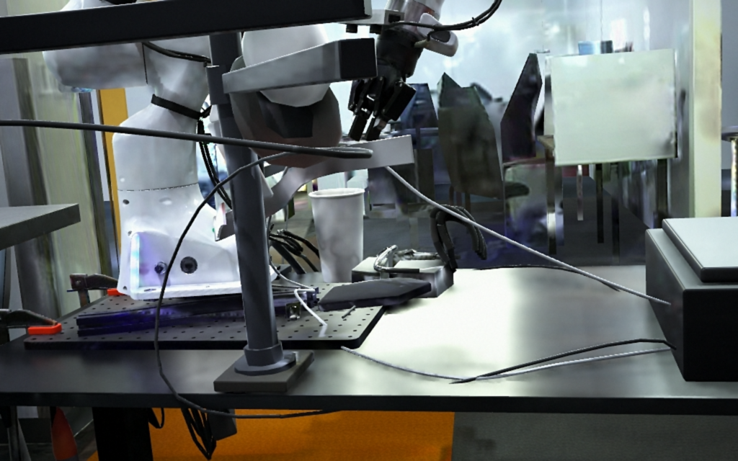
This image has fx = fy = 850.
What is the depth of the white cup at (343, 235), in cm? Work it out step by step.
Real span ≈ 7.5 cm
Edge pixels: (316, 235), (363, 235)
Apparent span = 363 - 316 = 47 px
Depth = focal length · real span / apparent span = 850 · 7.5 / 47 = 135.6 cm
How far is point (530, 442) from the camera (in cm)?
277.3
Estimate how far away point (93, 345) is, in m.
1.104
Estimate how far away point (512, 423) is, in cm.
293.3
